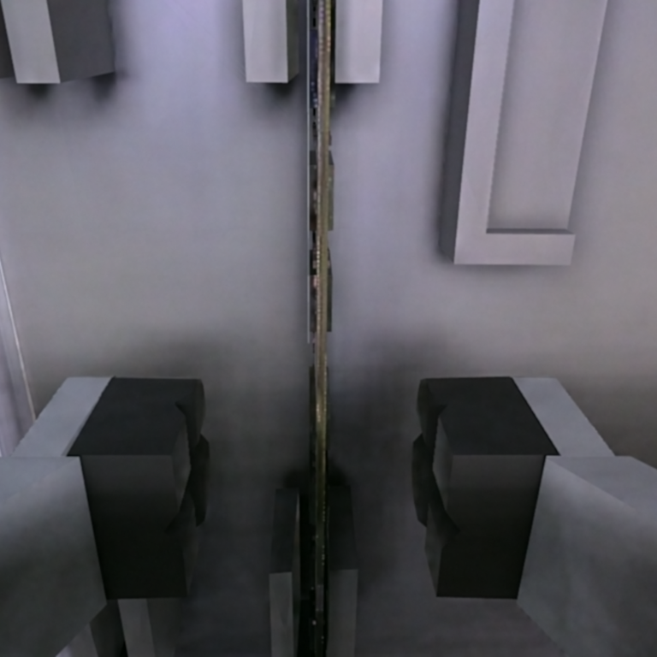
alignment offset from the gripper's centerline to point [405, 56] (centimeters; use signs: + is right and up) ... +1.4, +4.0
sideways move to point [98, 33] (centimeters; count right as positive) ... -2.8
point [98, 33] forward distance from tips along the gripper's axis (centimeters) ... 2.7
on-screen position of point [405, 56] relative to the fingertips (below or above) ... above
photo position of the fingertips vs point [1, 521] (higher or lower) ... higher
